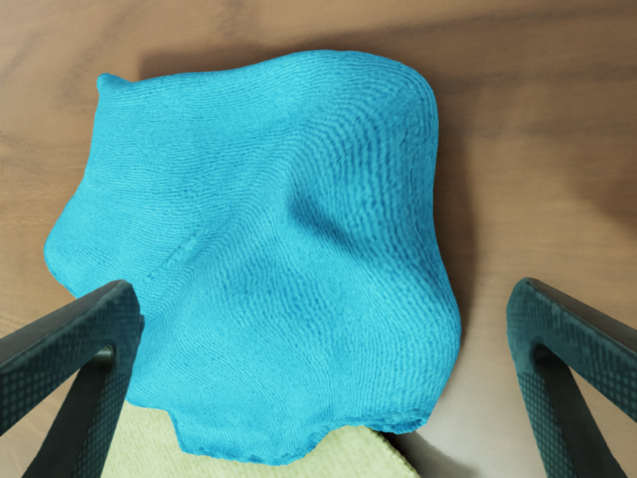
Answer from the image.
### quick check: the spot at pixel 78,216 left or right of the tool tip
left

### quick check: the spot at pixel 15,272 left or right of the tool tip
left

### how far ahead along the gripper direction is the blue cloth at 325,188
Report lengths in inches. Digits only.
1.2

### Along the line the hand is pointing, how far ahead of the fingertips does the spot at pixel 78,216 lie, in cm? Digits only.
9.3

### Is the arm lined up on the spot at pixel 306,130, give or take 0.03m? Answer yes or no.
yes

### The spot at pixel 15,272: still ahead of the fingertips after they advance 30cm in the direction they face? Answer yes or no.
no

